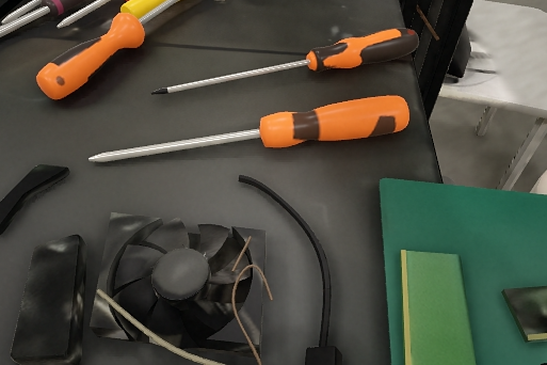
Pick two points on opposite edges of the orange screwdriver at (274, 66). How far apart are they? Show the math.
Actual size ≈ 25.5 cm
Endpoints: (151, 92), (418, 38)
Size in pixels = sqrt((418 - 151)^2 + (92 - 38)^2) = 272 px
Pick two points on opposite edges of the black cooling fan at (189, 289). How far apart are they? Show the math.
Actual size ≈ 9.8 cm
Endpoints: (99, 274), (263, 302)
Size in pixels = sqrt((263 - 99)^2 + (302 - 274)^2) = 166 px
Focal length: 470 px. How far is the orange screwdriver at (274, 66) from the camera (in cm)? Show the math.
Depth = focal length * actual size / size in pixels = 470 * 25.5 / 272 = 44.1 cm
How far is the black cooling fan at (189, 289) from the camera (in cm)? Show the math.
Depth = focal length * actual size / size in pixels = 470 * 9.8 / 166 = 27.7 cm
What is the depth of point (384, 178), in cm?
34.1
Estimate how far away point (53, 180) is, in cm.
33.7
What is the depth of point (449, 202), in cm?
32.7
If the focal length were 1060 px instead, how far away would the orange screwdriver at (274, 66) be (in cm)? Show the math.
Depth = focal length * actual size / size in pixels = 1060 * 25.5 / 272 = 99.4 cm
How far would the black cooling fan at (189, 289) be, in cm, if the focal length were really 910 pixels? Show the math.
Depth = focal length * actual size / size in pixels = 910 * 9.8 / 166 = 53.7 cm
